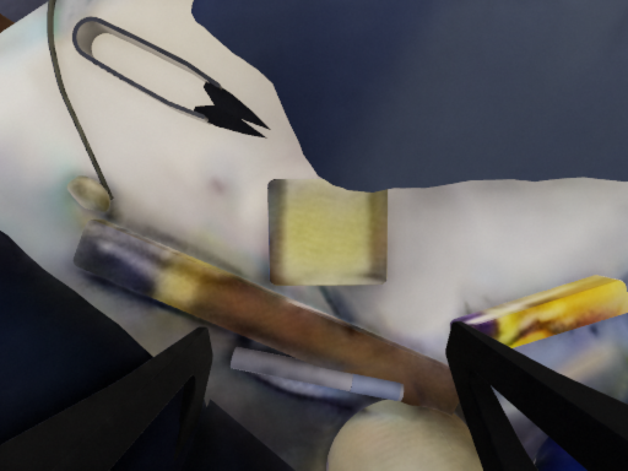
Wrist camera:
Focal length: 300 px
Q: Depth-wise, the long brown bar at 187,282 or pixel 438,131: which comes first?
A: Pixel 438,131.
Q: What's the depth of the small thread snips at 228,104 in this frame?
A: 15.4 cm.
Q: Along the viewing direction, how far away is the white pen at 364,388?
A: 15.9 cm.
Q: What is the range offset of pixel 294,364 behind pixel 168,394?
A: 8.7 cm.
